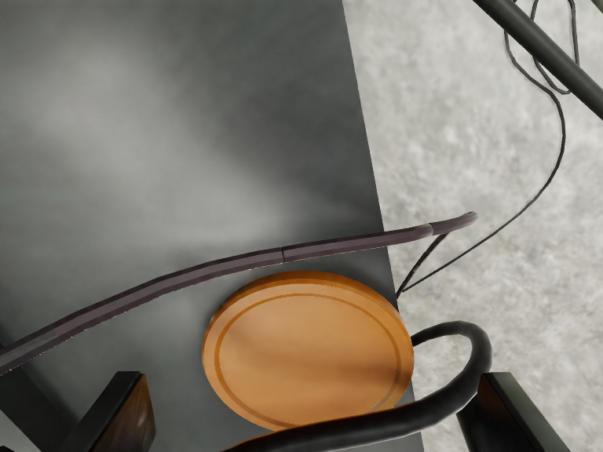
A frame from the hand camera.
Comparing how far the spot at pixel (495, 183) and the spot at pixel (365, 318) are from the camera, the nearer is the spot at pixel (365, 318).
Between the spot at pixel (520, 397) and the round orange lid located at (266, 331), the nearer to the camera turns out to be the spot at pixel (520, 397).
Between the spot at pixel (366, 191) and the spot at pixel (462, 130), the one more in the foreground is the spot at pixel (366, 191).
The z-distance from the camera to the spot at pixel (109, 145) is 0.093 meters.
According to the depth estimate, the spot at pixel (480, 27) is 0.798 meters from the camera.
